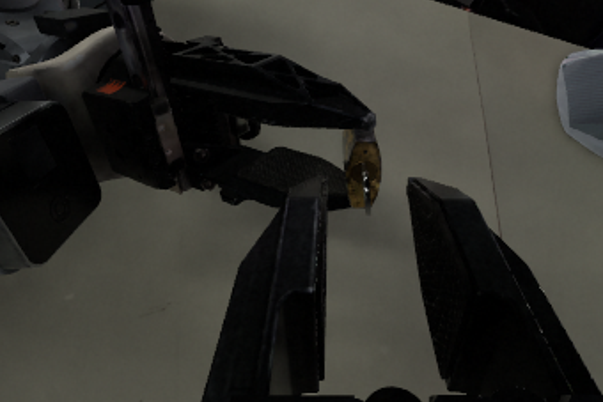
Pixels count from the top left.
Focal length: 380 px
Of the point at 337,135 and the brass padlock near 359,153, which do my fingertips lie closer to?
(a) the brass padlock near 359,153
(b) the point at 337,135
a
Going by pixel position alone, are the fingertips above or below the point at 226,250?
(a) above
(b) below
a
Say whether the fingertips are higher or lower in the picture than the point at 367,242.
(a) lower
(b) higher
b
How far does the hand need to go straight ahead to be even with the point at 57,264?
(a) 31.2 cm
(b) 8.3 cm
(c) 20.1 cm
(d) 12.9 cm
b
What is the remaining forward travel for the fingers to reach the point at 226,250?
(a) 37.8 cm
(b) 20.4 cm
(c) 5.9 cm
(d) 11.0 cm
d
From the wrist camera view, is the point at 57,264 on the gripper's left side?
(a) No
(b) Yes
b
